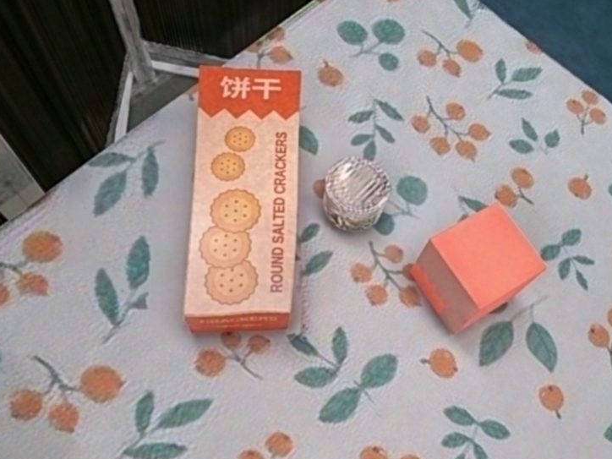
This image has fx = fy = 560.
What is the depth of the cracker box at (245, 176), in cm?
47.5
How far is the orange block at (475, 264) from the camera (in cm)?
47.2
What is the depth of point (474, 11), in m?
0.622
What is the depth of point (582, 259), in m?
0.536
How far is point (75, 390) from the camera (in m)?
0.415
